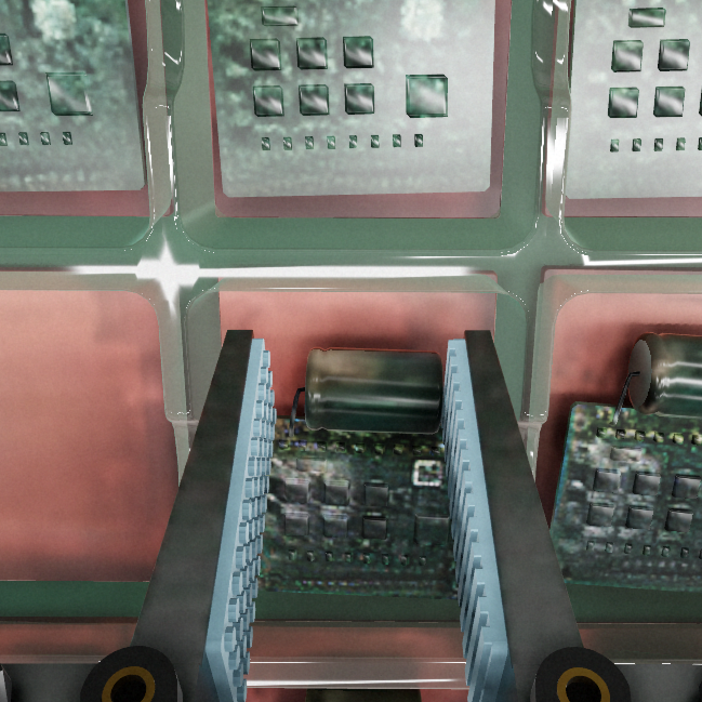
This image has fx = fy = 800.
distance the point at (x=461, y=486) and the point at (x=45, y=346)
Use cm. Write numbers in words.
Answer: Ten centimetres
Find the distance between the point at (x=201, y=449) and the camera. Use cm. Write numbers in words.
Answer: Thirteen centimetres
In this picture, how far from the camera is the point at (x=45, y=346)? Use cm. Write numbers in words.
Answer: Seventeen centimetres
